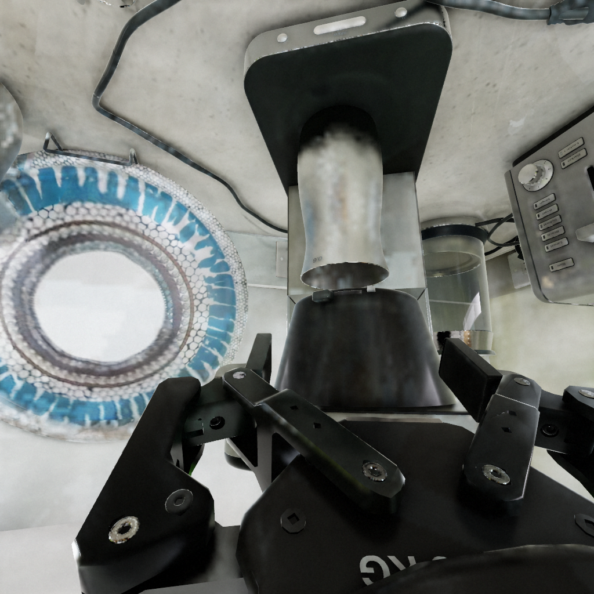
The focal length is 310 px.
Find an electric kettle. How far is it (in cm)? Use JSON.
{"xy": [426, 224], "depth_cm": 58.0}
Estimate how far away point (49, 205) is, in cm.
41.3
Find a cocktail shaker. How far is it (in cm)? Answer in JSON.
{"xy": [350, 185], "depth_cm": 26.7}
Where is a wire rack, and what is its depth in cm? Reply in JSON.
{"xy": [133, 157], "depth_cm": 40.3}
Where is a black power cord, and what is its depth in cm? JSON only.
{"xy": [148, 12], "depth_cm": 21.7}
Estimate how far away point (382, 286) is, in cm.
35.5
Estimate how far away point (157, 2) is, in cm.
21.4
